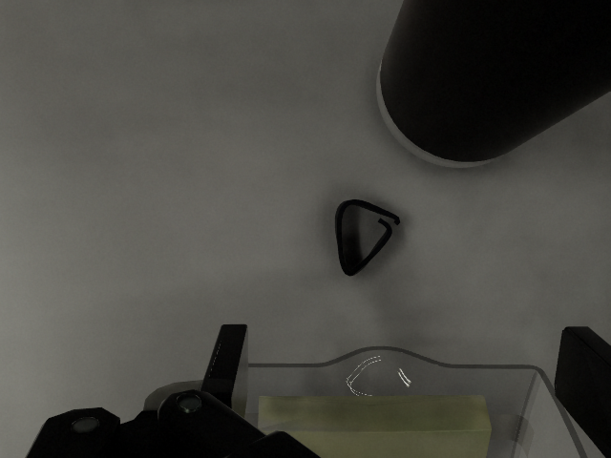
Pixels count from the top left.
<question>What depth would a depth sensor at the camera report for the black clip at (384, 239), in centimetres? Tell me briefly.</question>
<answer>Looks like 23.5cm.</answer>
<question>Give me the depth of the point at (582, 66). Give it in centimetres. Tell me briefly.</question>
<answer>The depth is 13.1cm.</answer>
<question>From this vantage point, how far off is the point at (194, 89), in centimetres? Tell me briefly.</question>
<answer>Maybe 25.4cm.</answer>
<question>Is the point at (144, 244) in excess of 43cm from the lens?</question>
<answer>No.</answer>
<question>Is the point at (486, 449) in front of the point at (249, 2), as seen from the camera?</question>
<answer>Yes.</answer>
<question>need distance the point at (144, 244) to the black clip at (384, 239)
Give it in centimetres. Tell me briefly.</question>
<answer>Around 10.4cm, point to point.</answer>
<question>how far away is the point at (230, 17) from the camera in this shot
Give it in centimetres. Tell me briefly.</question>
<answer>Looks like 25.8cm.</answer>
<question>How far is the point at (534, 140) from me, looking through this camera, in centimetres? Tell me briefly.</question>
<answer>About 25.4cm.</answer>
